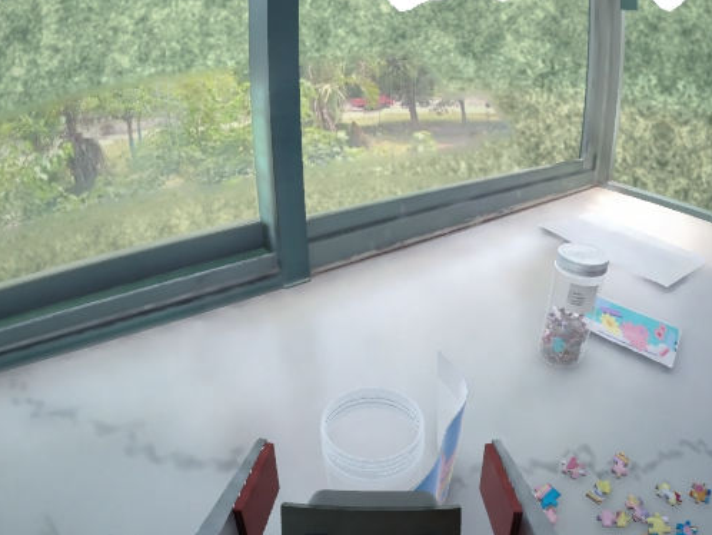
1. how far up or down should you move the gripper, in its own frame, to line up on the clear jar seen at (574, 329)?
0.020 m down
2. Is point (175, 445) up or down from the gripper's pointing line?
down
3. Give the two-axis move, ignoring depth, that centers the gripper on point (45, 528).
0.261 m left, 0.140 m down
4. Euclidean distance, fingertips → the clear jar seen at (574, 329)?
0.302 m
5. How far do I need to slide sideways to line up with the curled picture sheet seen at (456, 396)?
0.050 m right
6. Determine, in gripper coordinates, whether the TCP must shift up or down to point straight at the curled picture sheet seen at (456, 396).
down
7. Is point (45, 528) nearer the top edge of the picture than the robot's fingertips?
no
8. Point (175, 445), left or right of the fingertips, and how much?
0.179 m left
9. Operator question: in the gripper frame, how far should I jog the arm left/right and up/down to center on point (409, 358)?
0.028 m right, 0.058 m down
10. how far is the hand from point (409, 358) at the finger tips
0.285 m
